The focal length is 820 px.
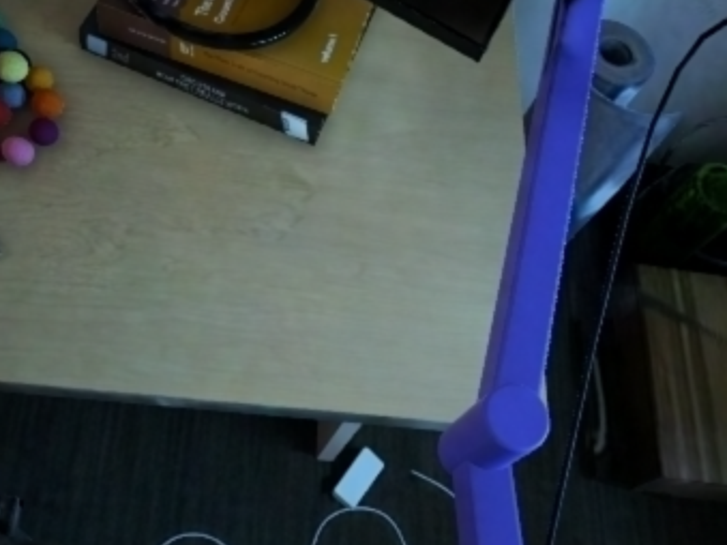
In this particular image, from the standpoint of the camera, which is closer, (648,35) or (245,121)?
(245,121)

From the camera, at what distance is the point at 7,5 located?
2.681 ft

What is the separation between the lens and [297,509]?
4.581 ft

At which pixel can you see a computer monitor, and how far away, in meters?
(466, 3), 0.662 meters

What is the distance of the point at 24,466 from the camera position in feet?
4.356

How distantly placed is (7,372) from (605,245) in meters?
1.389

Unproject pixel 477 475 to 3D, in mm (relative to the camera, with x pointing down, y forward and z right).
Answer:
(84, 343, 47)

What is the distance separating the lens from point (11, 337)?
67.3 cm

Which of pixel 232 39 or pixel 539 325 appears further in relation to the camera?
pixel 232 39

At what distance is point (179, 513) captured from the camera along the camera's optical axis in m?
1.350

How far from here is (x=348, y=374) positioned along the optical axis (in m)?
0.725

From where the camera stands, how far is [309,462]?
143.6 centimetres

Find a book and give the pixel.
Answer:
[322,50]

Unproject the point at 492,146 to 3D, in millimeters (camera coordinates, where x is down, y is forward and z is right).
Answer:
(-133, 872, 136)

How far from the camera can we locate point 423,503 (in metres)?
1.450

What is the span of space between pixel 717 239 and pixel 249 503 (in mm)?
1179

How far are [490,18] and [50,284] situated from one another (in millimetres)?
433

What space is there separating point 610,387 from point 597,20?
1.283m

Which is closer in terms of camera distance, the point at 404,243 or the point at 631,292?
the point at 404,243
